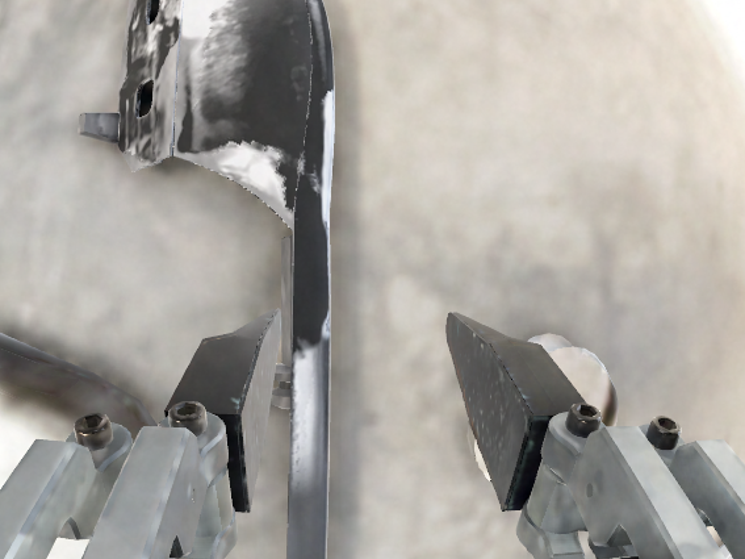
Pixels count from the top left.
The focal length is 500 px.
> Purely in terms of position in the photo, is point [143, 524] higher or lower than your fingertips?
lower
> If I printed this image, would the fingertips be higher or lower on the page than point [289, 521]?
higher
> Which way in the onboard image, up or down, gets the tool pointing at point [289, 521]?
down
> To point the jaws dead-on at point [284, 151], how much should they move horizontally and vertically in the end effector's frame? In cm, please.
2.6 cm left and 3.9 cm up
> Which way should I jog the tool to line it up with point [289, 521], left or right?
left
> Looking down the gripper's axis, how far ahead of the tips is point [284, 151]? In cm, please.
6.4 cm
